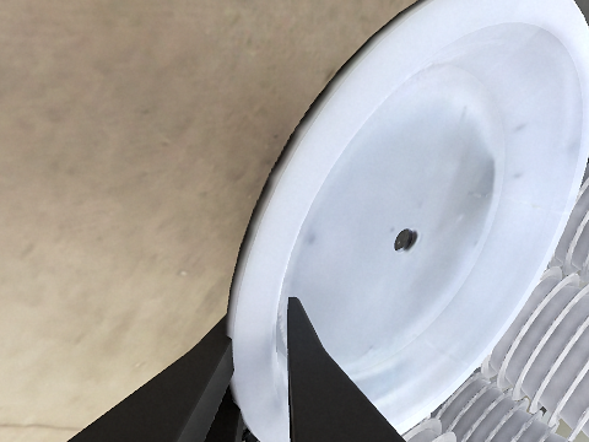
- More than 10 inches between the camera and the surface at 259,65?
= no
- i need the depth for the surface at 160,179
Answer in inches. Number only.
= 5
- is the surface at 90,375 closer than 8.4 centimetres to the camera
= no
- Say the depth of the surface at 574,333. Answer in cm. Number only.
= 33
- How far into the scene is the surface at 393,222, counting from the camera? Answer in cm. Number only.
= 13
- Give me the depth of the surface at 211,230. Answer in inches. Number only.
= 6
